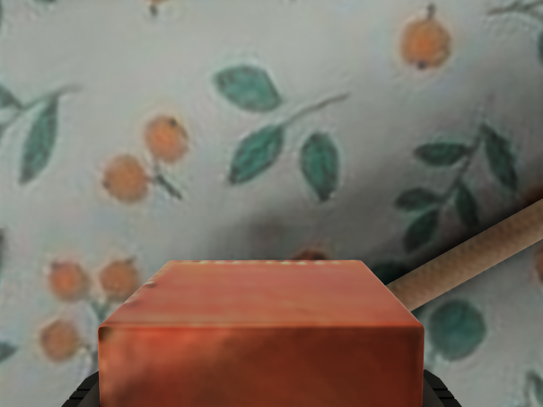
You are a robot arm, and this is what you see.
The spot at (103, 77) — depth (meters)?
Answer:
0.212 m.
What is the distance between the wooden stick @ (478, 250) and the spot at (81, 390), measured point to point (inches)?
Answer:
6.9 in.
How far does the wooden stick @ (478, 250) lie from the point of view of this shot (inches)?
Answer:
8.0 in.
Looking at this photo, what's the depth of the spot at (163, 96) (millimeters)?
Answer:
213 mm.
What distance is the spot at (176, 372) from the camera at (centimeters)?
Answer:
9.4 cm.
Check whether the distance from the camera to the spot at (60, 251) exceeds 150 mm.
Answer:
Yes.
